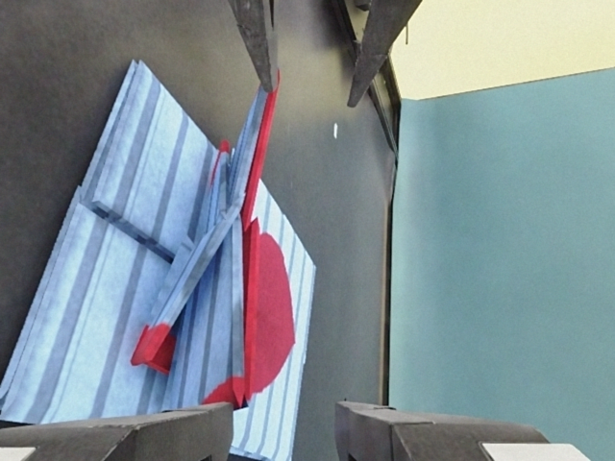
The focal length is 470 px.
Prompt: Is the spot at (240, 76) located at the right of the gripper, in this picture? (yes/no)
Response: no

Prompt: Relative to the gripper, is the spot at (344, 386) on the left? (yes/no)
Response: no

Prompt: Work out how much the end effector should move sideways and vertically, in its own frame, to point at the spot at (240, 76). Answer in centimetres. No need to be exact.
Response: left by 4 centimetres, up by 15 centimetres

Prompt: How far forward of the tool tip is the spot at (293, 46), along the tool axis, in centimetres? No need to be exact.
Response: 30 centimetres

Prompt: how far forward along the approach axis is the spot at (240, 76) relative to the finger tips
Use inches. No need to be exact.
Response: 7 inches

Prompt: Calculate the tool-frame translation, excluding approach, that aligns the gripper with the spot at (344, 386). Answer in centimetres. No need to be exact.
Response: right by 5 centimetres, down by 14 centimetres

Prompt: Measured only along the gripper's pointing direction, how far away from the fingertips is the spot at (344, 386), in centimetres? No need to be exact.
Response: 35 centimetres

